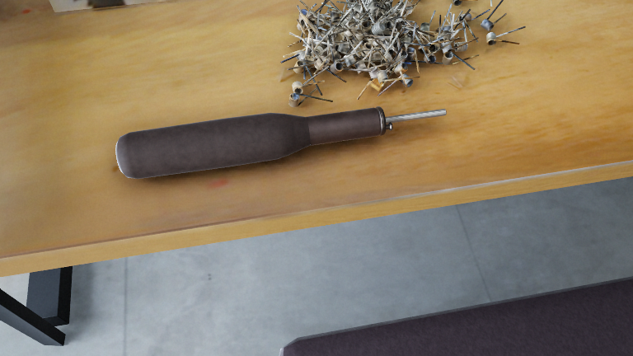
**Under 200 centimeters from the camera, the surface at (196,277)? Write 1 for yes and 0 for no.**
1

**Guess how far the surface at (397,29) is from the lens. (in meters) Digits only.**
0.222

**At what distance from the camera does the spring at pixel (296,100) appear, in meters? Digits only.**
0.210

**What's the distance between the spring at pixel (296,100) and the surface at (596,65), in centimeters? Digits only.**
13.4

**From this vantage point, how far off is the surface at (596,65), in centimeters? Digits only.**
22.9

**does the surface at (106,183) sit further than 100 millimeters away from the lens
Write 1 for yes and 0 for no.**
1

